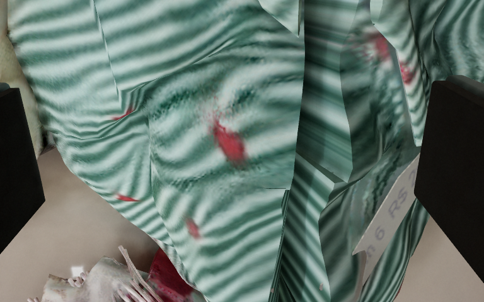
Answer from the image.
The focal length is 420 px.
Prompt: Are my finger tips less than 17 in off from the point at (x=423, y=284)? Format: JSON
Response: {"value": true}

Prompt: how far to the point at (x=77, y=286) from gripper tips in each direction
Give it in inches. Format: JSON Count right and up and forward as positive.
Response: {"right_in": -3.1, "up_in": -4.3, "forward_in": 3.1}

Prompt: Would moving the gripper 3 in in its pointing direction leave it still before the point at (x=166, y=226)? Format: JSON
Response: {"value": false}

